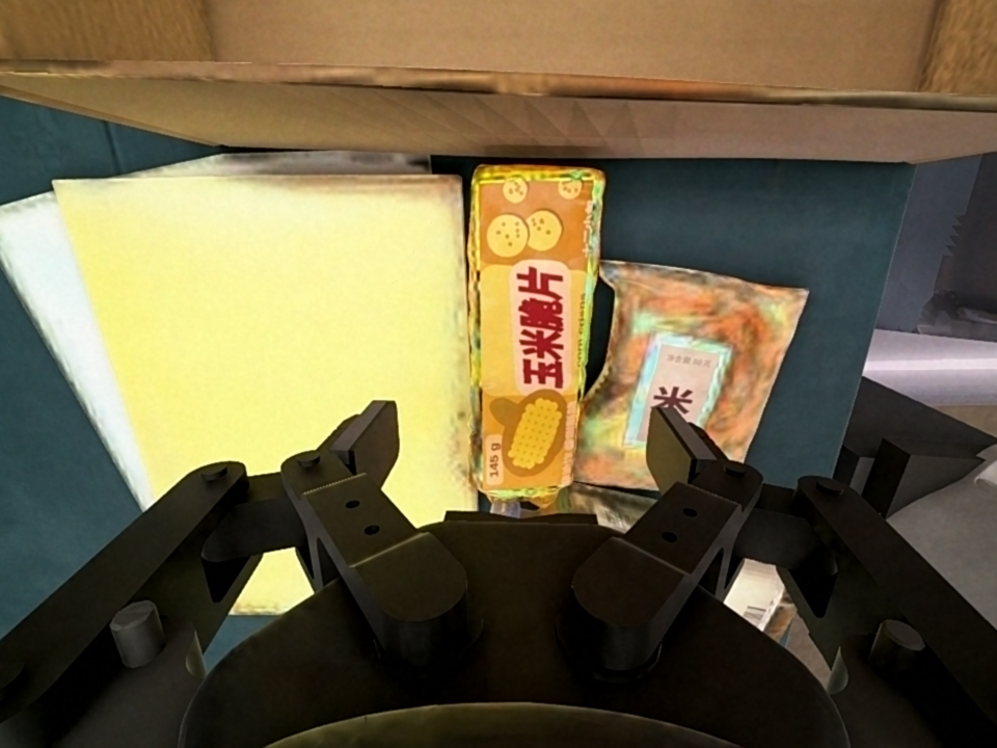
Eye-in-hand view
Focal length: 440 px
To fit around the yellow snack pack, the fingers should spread 59 mm.
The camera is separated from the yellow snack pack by 210 mm.
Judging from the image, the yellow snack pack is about 170 mm long.
